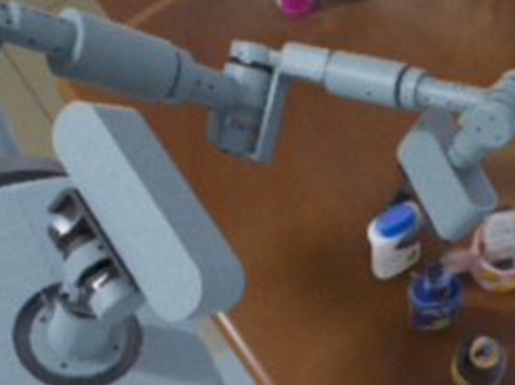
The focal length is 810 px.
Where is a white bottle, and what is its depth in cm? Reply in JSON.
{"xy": [385, 247], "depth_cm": 116.1}
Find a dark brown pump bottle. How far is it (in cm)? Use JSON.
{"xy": [480, 375], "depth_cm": 114.3}
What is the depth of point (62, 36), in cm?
83.6
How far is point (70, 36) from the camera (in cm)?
84.3
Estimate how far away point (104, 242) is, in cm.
49.0
